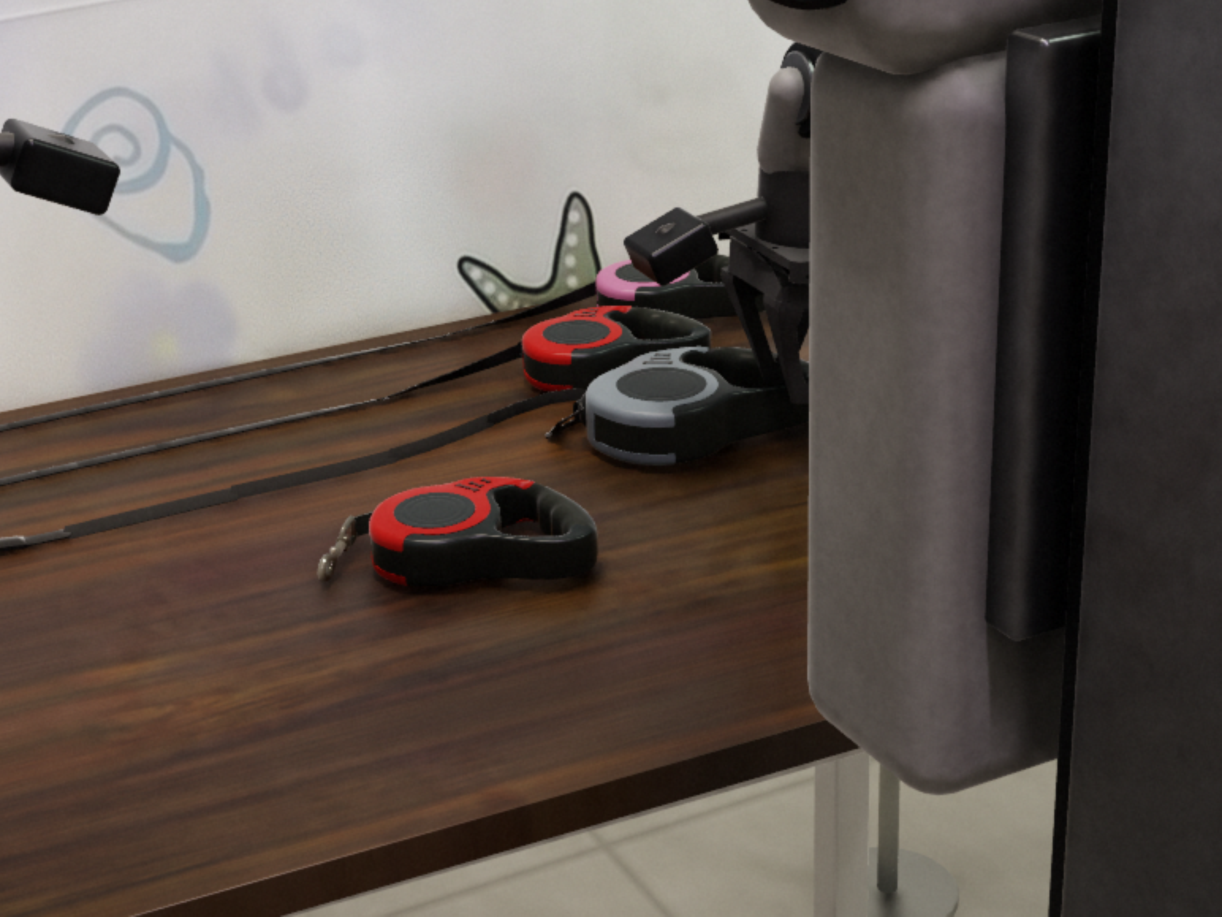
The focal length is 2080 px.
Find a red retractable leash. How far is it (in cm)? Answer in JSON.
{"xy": [469, 510], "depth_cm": 115.9}
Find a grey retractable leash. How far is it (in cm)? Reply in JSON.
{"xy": [711, 407], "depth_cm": 126.5}
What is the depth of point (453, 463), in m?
1.301
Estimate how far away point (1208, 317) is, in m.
0.631
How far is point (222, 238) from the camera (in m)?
1.461
